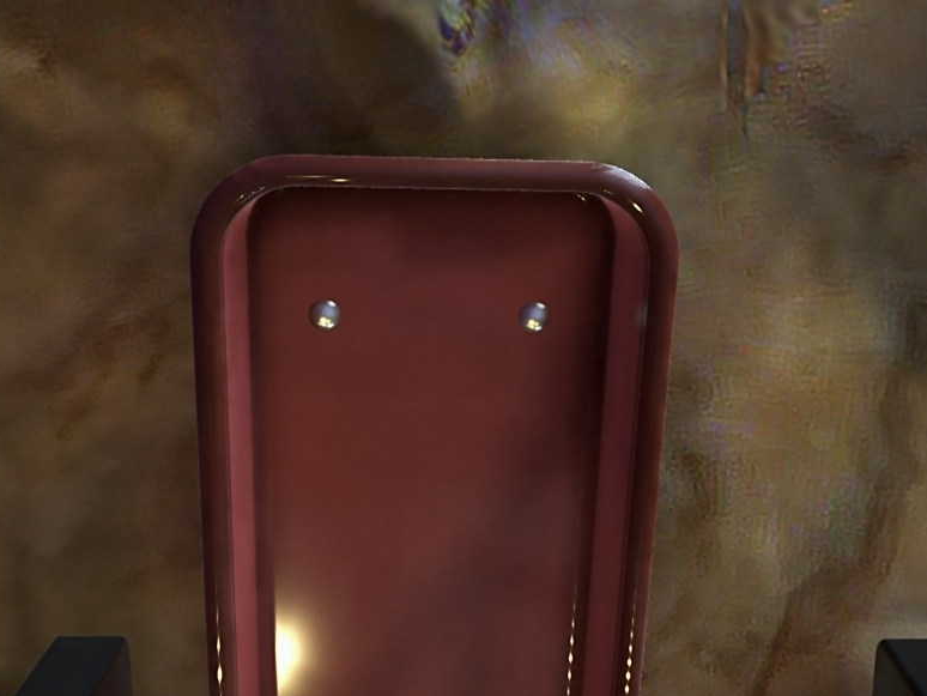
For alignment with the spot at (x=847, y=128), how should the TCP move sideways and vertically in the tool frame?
It needs 46 mm right and 57 mm up.
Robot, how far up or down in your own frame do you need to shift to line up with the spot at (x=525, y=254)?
I'd say 44 mm up.
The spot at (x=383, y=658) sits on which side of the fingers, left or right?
My answer: left.
